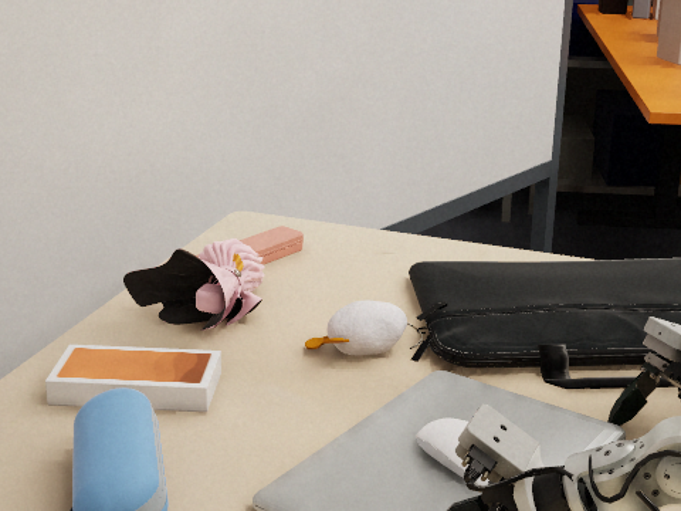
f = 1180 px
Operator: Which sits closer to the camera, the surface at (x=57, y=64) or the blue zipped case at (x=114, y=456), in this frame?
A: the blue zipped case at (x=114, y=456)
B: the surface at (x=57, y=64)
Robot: A
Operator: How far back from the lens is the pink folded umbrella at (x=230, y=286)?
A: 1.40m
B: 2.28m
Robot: A
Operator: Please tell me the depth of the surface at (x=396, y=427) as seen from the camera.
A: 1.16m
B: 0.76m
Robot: A
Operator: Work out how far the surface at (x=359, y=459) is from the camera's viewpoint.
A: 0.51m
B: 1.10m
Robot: B
